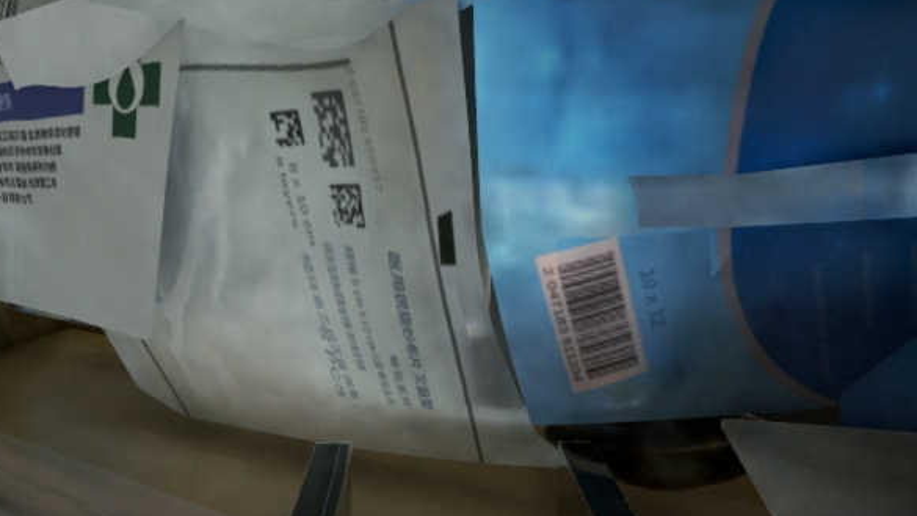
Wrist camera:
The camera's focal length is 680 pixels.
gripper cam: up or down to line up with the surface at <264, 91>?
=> Up
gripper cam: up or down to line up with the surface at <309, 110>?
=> Up
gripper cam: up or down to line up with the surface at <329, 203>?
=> Up
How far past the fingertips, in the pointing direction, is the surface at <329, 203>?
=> 0.9 cm
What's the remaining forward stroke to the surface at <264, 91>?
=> 1.2 cm
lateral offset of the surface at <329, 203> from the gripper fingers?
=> Left 2.6 cm
